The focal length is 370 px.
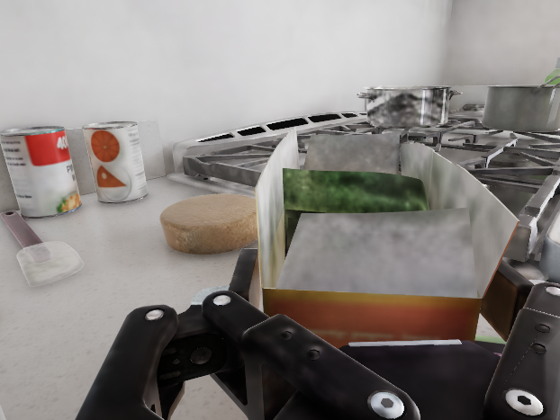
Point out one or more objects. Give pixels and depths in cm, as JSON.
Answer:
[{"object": "white label can", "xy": [115, 145], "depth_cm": 51.9}, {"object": "metal pot", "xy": [509, 107], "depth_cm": 77.2}, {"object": "red label can", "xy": [31, 169], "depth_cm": 47.6}, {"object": "light brown round disc", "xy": [239, 227], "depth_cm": 37.7}, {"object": "spatula", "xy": [42, 260], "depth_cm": 36.3}]

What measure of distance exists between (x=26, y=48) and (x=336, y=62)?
0.759 metres

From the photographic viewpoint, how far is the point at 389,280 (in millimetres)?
112

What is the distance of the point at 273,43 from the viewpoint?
2.796ft

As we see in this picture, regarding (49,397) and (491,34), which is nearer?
(49,397)

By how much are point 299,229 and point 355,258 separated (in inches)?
0.79

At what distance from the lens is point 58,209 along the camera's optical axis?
50.3cm

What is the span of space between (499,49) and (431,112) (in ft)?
3.045

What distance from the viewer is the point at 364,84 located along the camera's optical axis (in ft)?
3.852

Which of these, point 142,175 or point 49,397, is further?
point 142,175

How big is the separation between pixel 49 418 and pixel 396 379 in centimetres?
20.6

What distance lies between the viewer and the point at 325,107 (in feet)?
3.440

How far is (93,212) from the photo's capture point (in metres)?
0.514

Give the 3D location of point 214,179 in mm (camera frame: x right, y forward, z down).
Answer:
(-119, 674, -56)

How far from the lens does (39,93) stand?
541mm

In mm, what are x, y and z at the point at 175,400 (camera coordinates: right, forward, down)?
(-29, 103, 53)

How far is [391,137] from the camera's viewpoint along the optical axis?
22.5 cm

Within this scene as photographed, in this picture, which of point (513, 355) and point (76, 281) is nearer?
point (513, 355)
